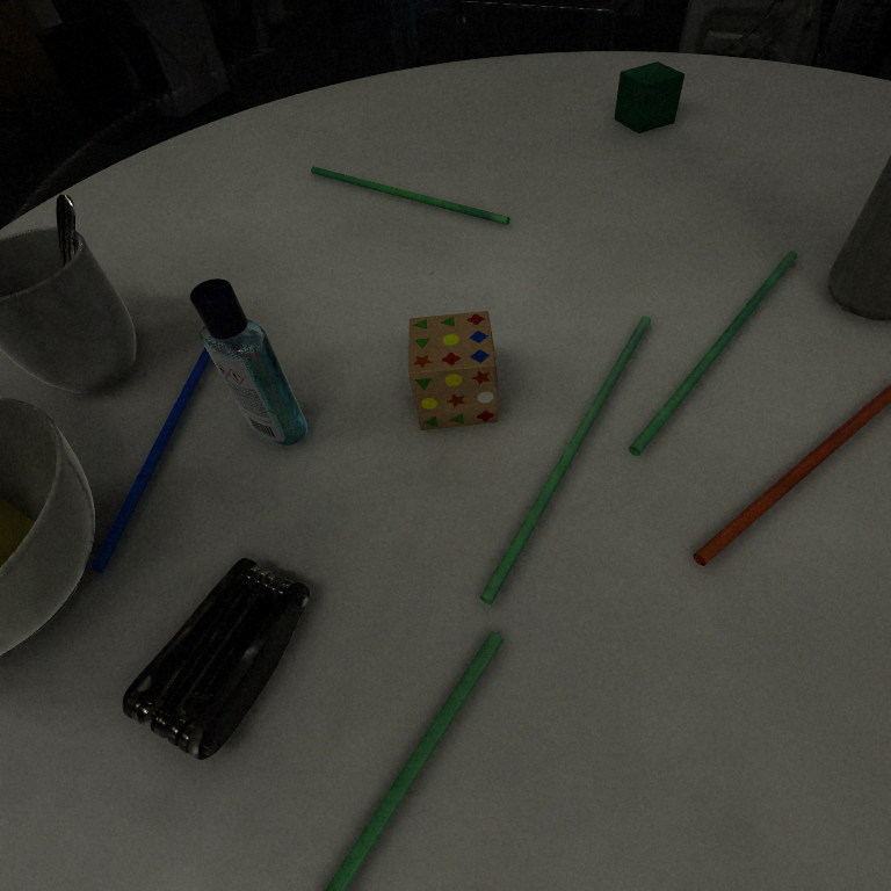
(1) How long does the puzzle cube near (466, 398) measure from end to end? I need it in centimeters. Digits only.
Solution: 7.5
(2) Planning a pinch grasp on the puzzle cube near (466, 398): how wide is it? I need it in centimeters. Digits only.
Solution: 5.3
